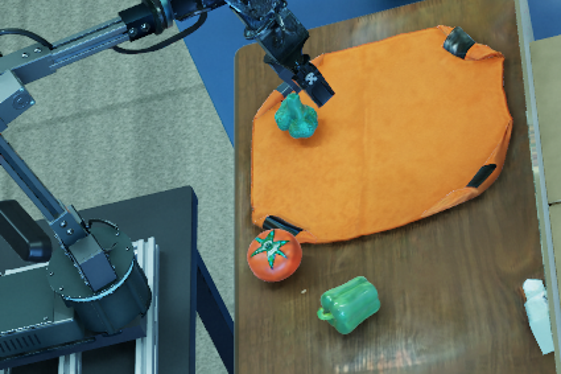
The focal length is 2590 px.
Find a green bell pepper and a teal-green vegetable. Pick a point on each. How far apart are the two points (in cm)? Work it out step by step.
Green bell pepper: pixel (345, 307), depth: about 270.2 cm
Teal-green vegetable: pixel (304, 123), depth: about 293.4 cm
Gap in the image plane: about 20.0 cm
Depth gap = 293.4 - 270.2 = 23.2 cm
Total distance = sqrt(gap in the image plane^2 + depth gap^2) = sqrt(20.0^2 + 23.2^2) = 30.6 cm
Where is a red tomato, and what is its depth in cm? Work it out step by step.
Position in the image: (285, 250)
Edge pixels: (254, 274), (292, 236)
Apparent size = sqrt((292 - 254)^2 + (274 - 236)^2) = 54 px
Actual size: about 5.8 cm
Distance = focal length * actual size / apparent size = 2590 * 5.8 / 54 = 278.2 cm
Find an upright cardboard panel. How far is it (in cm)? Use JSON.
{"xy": [524, 41], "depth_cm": 274.9}
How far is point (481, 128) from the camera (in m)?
2.889
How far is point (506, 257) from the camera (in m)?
2.749
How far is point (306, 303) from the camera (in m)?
2.780
